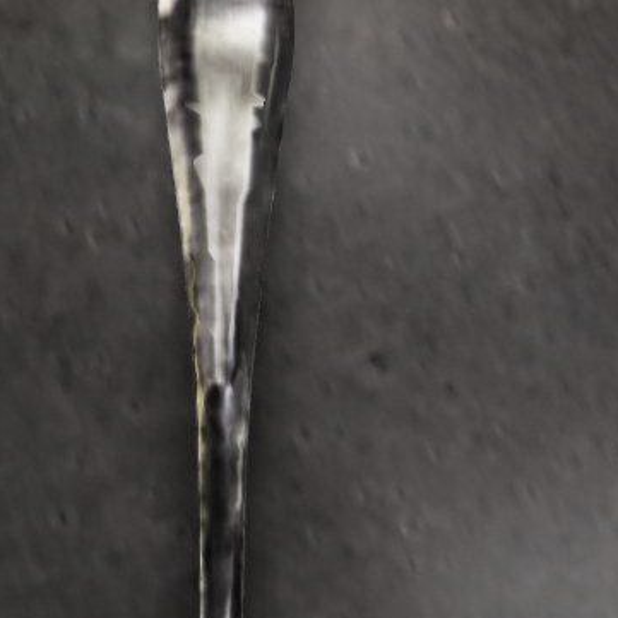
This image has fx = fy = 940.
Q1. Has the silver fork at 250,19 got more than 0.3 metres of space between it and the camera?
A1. No

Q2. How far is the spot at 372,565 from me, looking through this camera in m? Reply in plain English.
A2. The depth is 0.124 metres.

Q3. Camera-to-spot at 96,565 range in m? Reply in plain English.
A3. 0.123 metres from the camera.

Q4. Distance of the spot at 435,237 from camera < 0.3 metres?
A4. Yes

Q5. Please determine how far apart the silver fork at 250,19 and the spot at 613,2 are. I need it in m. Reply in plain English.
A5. The distance is about 0.055 metres.

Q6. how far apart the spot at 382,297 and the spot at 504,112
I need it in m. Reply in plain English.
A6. Estimated: 0.034 metres.

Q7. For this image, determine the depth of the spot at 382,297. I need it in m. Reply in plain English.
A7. The depth is 0.133 metres.

